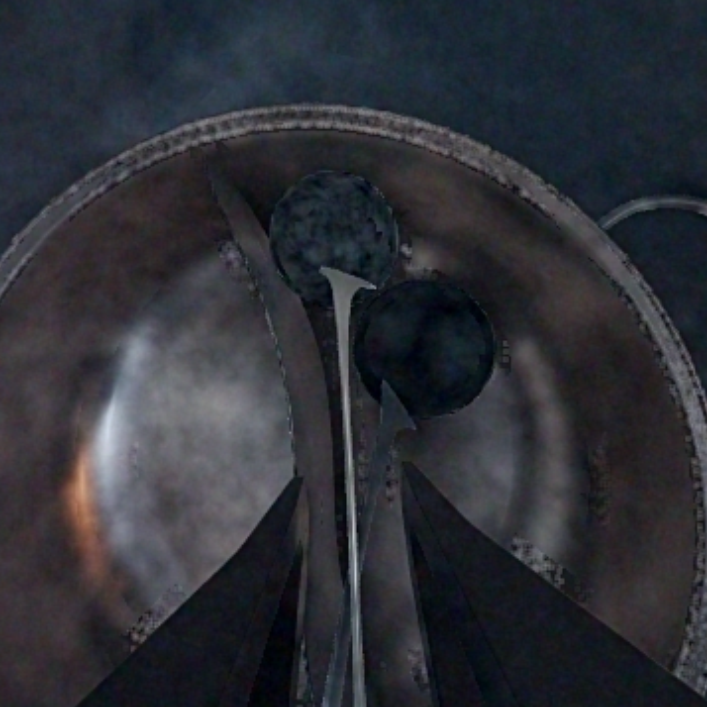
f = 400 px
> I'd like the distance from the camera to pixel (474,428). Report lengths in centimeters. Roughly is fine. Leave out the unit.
21
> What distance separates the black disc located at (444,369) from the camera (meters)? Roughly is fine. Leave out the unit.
0.21
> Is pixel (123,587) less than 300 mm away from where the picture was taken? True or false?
true
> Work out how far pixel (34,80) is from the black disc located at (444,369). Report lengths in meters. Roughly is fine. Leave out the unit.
0.22
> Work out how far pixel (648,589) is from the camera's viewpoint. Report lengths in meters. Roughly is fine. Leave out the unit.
0.15
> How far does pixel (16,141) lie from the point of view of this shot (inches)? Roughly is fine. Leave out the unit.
7
